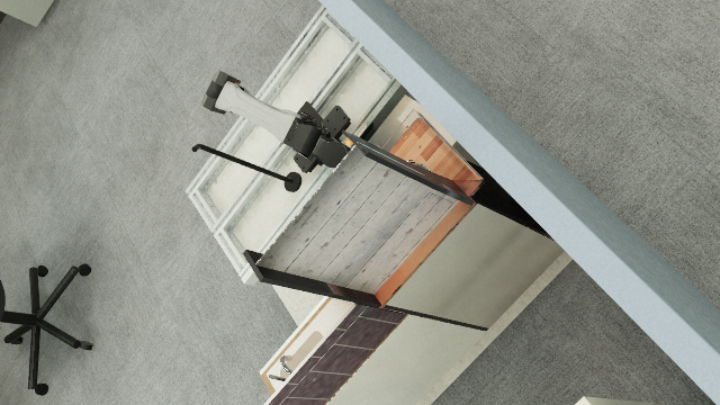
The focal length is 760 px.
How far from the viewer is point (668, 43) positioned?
2.16 meters

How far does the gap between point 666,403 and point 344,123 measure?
110.4 cm

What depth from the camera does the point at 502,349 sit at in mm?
2246

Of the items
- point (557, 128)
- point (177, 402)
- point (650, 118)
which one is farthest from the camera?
point (177, 402)

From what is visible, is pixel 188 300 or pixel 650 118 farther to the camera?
pixel 188 300

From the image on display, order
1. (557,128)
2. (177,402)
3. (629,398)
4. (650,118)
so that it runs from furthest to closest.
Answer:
(177,402) > (557,128) > (650,118) > (629,398)

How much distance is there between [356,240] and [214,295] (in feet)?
4.94

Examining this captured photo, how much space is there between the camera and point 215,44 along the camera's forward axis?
3.42 m

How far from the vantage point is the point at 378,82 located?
2090 millimetres

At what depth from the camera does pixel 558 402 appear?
83.03 inches

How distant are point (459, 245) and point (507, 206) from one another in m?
0.19

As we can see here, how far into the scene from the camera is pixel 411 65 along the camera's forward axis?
1.62 metres

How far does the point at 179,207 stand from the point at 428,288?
1.69 meters

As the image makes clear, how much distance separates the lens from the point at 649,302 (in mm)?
1211

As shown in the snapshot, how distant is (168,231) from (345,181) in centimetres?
196.9

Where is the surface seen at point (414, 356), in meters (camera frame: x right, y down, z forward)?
(0.154, 0.433, 2.138)

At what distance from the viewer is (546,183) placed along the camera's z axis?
4.779ft

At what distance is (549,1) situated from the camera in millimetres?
2430

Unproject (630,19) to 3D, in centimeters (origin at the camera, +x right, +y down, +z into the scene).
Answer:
(80.2, -54.2, 224.9)

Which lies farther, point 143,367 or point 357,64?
point 143,367

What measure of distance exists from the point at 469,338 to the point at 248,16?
1819 millimetres

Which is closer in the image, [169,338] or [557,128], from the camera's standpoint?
[557,128]

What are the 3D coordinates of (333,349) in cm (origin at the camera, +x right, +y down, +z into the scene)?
(-6.5, 36.2, 186.9)
